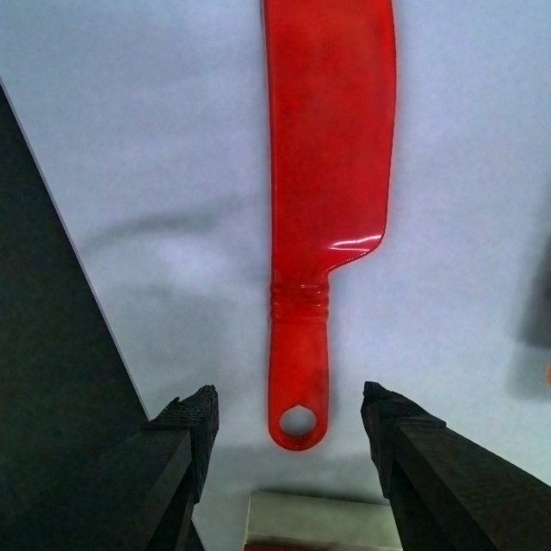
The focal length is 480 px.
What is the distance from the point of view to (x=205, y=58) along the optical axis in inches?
5.91

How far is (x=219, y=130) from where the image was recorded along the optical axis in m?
0.159

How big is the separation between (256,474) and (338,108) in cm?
16.3

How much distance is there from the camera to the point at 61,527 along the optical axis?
0.250ft

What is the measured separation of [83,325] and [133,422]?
0.052 m

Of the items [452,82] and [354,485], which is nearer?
[452,82]

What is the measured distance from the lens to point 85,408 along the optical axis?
0.217 meters

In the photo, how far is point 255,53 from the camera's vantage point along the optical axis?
0.149 meters

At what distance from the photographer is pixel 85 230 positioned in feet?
0.572

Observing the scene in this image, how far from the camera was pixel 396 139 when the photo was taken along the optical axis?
15.9cm

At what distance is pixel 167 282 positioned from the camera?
0.599 ft

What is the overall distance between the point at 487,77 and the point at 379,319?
0.298 ft

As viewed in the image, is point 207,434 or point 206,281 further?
point 206,281

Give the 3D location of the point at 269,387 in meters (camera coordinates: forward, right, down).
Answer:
(0.195, -0.003, 0.045)

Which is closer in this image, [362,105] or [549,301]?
[362,105]

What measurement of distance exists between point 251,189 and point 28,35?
0.271 feet

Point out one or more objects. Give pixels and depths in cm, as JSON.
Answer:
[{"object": "toy knife", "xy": [350, 149], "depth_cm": 15.5}]

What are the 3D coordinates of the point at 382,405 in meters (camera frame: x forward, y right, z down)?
(0.124, 0.028, 0.033)
